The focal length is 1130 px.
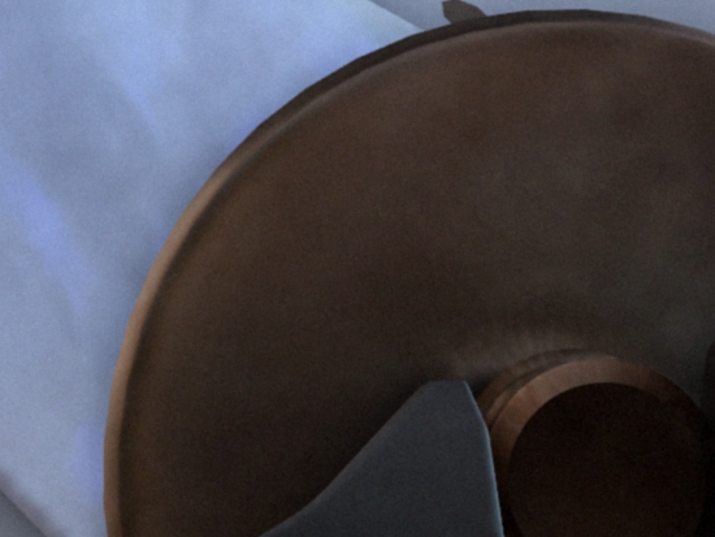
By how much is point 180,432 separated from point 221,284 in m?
0.011

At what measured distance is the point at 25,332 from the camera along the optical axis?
114 millimetres

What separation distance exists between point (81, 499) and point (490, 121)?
0.057 metres

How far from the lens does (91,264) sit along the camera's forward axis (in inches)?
4.50

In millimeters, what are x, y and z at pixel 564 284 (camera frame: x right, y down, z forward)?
(15, 1, 82)

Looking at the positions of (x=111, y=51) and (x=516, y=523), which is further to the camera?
(x=111, y=51)

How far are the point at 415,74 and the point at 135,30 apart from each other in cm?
4.3

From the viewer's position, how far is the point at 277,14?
0.117 meters

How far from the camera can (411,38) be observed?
8.6 centimetres

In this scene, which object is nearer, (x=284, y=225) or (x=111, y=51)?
(x=284, y=225)

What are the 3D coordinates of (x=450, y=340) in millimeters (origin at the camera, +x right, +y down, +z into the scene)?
(7, 5, 82)

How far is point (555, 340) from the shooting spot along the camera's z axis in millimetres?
82

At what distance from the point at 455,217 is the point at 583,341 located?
1.3 cm

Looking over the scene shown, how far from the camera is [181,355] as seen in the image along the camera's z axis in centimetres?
8.3

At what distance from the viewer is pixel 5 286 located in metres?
0.114

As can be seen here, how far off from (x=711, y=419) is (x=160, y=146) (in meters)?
0.064

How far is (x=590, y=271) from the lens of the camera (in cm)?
8.2

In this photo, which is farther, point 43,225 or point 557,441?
point 43,225

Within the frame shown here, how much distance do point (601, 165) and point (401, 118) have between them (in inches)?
0.60

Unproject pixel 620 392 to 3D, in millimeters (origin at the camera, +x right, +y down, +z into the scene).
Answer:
(16, 8, 68)

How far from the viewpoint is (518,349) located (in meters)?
0.082
